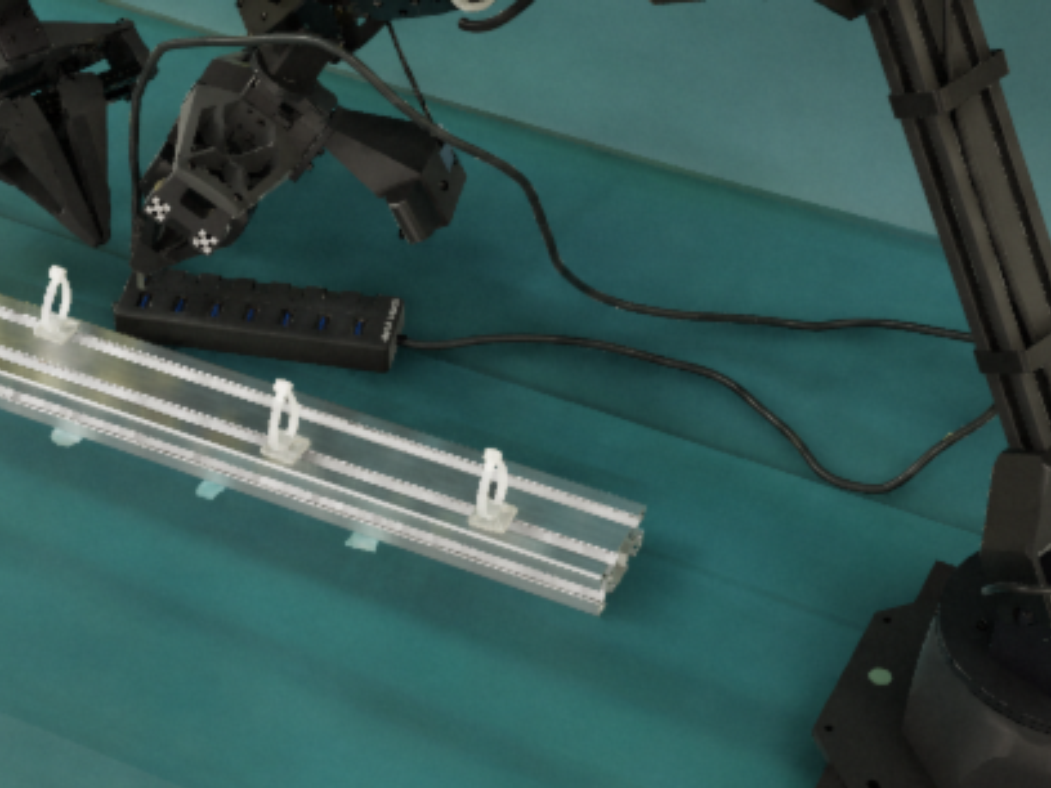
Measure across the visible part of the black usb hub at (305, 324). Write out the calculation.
Physical size ≈ 17.0 cm
Edge pixels: (119, 301), (409, 337)
Apparent size = √((409 - 119)² + (337 - 301)²) = 292 px
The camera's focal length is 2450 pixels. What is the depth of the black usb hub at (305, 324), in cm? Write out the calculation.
Distance = focal length × physical size / apparent size = 2450 × 17.0 / 292 = 142.6 cm
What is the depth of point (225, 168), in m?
1.297
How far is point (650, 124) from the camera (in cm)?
152.6
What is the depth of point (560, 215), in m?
1.501
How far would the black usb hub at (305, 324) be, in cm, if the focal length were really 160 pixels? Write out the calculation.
Distance = focal length × physical size / apparent size = 160 × 17.0 / 292 = 9.3 cm
